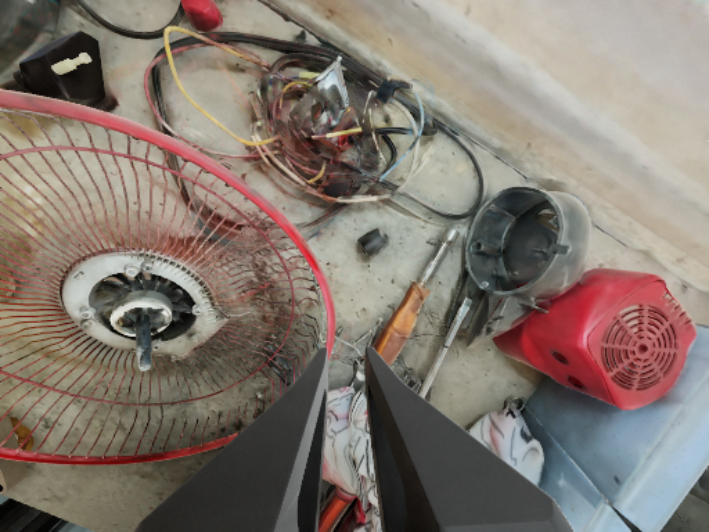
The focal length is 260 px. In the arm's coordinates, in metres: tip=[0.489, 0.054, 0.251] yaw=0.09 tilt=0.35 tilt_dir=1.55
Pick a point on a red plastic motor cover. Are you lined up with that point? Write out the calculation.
Red plastic motor cover: pixel (608, 297)
Spot straight below the gripper: (337, 297)
Error right in the image ≈ 0.198 m
Error up in the image ≈ 0.011 m
Image right, in the arm's axes = (cos(yaw), sin(yaw)) = (cos(0.09), sin(0.09)) = (0.996, 0.090)
Image up, in the arm's axes = (-sin(yaw), cos(yaw)) = (-0.090, 0.996)
Move = error right * image right + error up * image up = 0.198 * (0.996, 0.090) + 0.011 * (-0.090, 0.996) = (0.196, 0.029) m
New position = tip + move = (0.489, 0.054) + (0.196, 0.029) = (0.685, 0.083) m
Length of the move = sqrt(0.196^2 + 0.029^2) = 0.198 m
Lined up (within 0.02 m)? 0.198 >= 0.02, so no
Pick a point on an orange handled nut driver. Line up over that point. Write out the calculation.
Orange handled nut driver: pixel (405, 315)
Spot straight below the gripper: (337, 297)
Error right in the image ≈ 0.066 m
Error up in the image ≈ -0.015 m
Image right, in the arm's axes = (cos(yaw), sin(yaw)) = (cos(0.09), sin(0.09)) = (0.996, 0.090)
Image up, in the arm's axes = (-sin(yaw), cos(yaw)) = (-0.090, 0.996)
Move = error right * image right + error up * image up = 0.066 * (0.996, 0.090) + (-0.015) * (-0.090, 0.996) = (0.067, -0.009) m
New position = tip + move = (0.489, 0.054) + (0.067, -0.009) = (0.556, 0.045) m
Length of the move = sqrt(0.067^2 + (-0.009)^2) = 0.068 m
Already lined up (within 0.02 m)? 0.068 >= 0.02, so no
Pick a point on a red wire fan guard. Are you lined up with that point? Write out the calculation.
Red wire fan guard: pixel (183, 313)
Spot straight below the gripper: (337, 297)
Error right in the image ≈ -0.131 m
Error up in the image ≈ -0.004 m
Image right, in the arm's axes = (cos(yaw), sin(yaw)) = (cos(0.09), sin(0.09)) = (0.996, 0.090)
Image up, in the arm's axes = (-sin(yaw), cos(yaw)) = (-0.090, 0.996)
Move = error right * image right + error up * image up = -0.131 * (0.996, 0.090) + (-0.004) * (-0.090, 0.996) = (-0.130, -0.016) m
New position = tip + move = (0.489, 0.054) + (-0.130, -0.016) = (0.359, 0.038) m
Length of the move = sqrt((-0.130)^2 + (-0.016)^2) = 0.131 m
Lined up (within 0.02 m)? 0.131 >= 0.02, so no
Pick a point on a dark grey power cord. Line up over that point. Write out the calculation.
Dark grey power cord: pixel (175, 22)
Spot straight below the gripper: (337, 297)
Error right in the image ≈ -0.142 m
Error up in the image ≈ 0.255 m
Image right, in the arm's axes = (cos(yaw), sin(yaw)) = (cos(0.09), sin(0.09)) = (0.996, 0.090)
Image up, in the arm's axes = (-sin(yaw), cos(yaw)) = (-0.090, 0.996)
Move = error right * image right + error up * image up = -0.142 * (0.996, 0.090) + 0.255 * (-0.090, 0.996) = (-0.164, 0.241) m
New position = tip + move = (0.489, 0.054) + (-0.164, 0.241) = (0.325, 0.295) m
Length of the move = sqrt((-0.164)^2 + 0.241^2) = 0.292 m
Already lined up (within 0.02 m)? 0.292 >= 0.02, so no
